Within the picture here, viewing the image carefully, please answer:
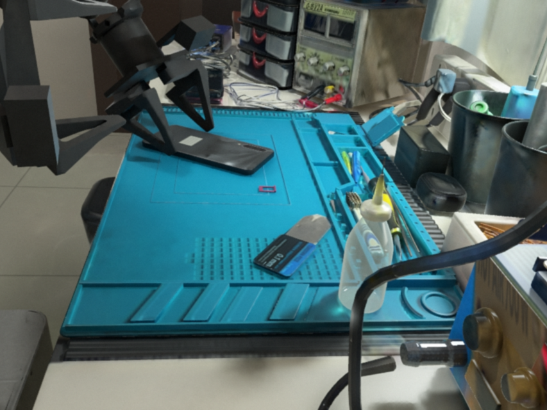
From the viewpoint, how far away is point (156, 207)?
1.636ft

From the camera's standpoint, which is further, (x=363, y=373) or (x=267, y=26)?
(x=267, y=26)

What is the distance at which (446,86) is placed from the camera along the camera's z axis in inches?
26.48

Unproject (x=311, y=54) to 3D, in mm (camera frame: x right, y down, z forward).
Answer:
(64, -256, 834)

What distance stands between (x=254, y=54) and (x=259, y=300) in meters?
0.62

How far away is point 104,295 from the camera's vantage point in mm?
380

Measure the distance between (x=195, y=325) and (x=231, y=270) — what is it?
0.07 meters

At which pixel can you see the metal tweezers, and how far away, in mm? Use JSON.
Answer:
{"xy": [393, 202], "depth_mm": 526}

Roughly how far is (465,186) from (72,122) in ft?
1.39

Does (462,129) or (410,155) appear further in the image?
(410,155)

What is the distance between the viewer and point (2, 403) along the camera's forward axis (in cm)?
84.7

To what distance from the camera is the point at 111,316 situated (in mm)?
361

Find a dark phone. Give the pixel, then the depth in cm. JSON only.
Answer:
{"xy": [221, 155], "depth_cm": 59.8}

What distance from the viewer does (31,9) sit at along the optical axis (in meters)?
0.32

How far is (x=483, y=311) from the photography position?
11.39 inches

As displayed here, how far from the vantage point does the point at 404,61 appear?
0.86 metres

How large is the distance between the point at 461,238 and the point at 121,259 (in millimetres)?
291

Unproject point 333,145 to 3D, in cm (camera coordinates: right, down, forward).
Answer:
(7.9, -7.9, 65.1)

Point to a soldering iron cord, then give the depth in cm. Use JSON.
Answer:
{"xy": [515, 234], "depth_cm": 16.9}
